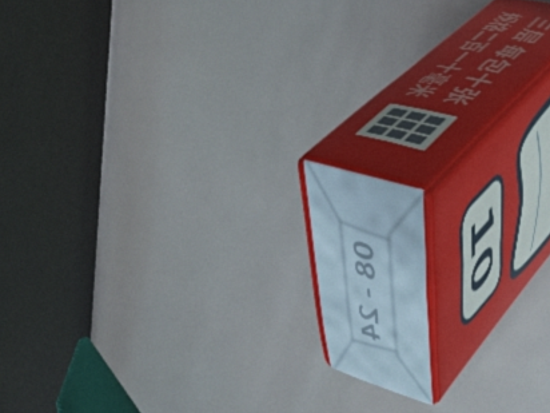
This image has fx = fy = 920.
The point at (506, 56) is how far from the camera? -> I'd estimate 179 millimeters.
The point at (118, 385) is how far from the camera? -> I'd estimate 102 millimeters.
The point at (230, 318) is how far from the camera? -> I'd estimate 344 millimeters.
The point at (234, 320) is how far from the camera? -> I'd estimate 343 millimeters.
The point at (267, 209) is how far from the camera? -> I'd estimate 297 millimeters.
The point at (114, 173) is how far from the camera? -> I'd estimate 338 millimeters.
